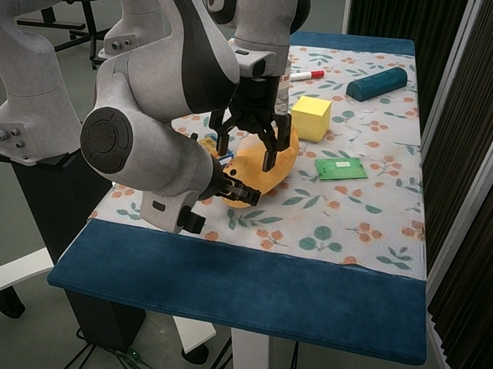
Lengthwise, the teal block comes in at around 17.4 centimetres.
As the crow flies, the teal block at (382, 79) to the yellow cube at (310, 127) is 30.7 centimetres.
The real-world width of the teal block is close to 5.6 centimetres.
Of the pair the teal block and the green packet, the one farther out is the teal block.
